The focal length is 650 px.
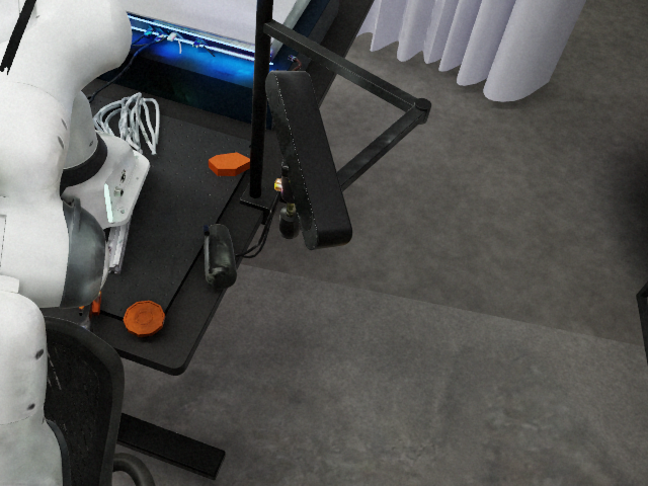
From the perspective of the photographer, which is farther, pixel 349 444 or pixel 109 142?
pixel 349 444

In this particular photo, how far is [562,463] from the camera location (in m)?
1.750

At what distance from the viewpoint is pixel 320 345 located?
6.201 ft

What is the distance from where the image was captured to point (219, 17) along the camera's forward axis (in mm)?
1335

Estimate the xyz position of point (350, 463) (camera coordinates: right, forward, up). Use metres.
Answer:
(0.069, 1.684, -0.567)

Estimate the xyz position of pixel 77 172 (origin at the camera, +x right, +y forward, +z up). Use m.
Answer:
(-0.371, 0.971, 0.106)

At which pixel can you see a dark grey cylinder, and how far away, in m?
(217, 267), 1.050 m

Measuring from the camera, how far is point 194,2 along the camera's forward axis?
53.53 inches

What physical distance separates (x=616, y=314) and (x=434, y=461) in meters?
0.803

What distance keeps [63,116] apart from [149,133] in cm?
58.8

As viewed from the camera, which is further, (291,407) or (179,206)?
(291,407)

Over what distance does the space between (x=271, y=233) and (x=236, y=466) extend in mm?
771

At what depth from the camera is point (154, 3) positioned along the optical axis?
134.2 cm

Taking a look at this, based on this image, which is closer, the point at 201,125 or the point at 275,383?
the point at 201,125

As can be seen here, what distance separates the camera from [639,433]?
5.999 feet

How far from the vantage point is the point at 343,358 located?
1872 millimetres

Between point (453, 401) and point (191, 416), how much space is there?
716 mm

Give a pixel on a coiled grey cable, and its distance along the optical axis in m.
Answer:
(139, 101), 1.285 m

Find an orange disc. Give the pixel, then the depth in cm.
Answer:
(144, 317), 101.3 cm

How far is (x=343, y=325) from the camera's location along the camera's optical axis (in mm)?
1942
